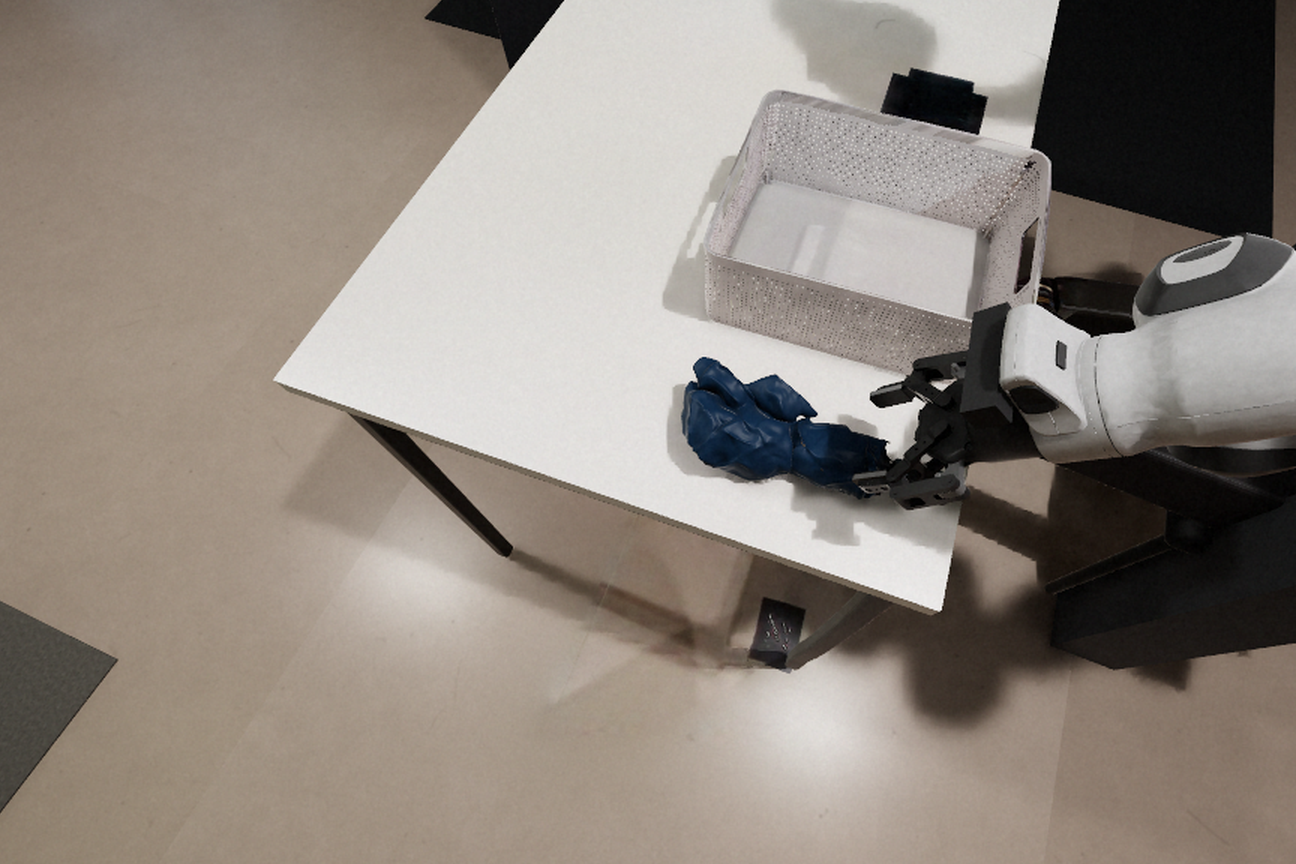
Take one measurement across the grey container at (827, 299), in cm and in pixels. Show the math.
Actual size ~ 30.5 cm
Opposite edges: (847, 359), (908, 118)
Size in pixels = sqrt((908 - 847)**2 + (359 - 118)**2) = 249 px
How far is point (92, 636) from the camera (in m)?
1.31
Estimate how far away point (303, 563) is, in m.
1.39
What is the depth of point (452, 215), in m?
0.81
